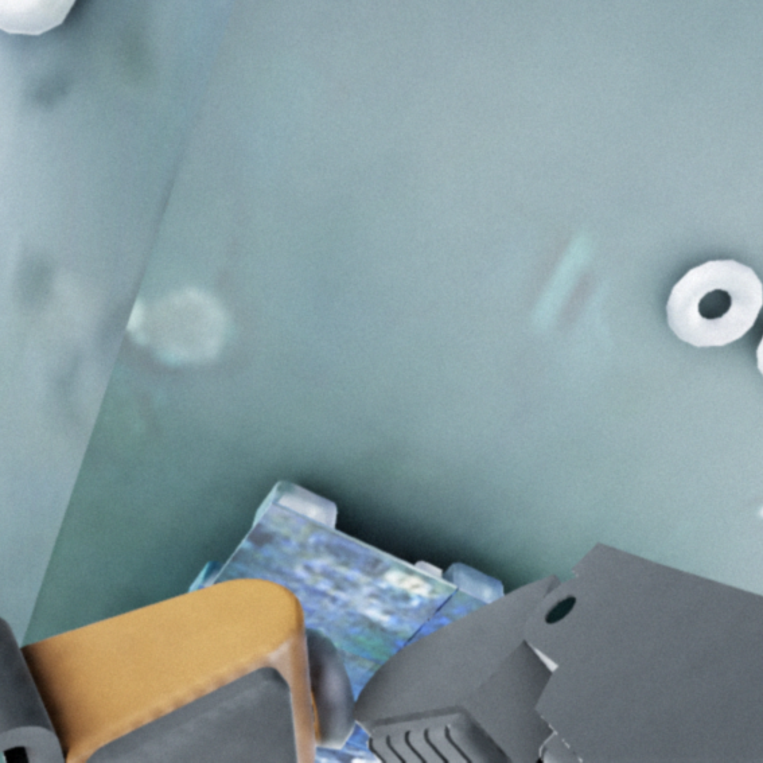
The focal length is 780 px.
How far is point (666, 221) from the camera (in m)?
0.129
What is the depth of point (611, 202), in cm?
12.7
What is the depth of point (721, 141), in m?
0.123
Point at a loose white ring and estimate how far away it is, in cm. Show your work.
Position in the image: (719, 329)
Endpoints: (666, 306), (762, 300)
Apparent span = sqrt((762 - 666)**2 + (306 - 300)**2) = 96 px
Actual span ~ 1.6 cm
Distance from the camera = focal length * actual span / apparent span = 780 * 1.6 / 96 = 13.0 cm
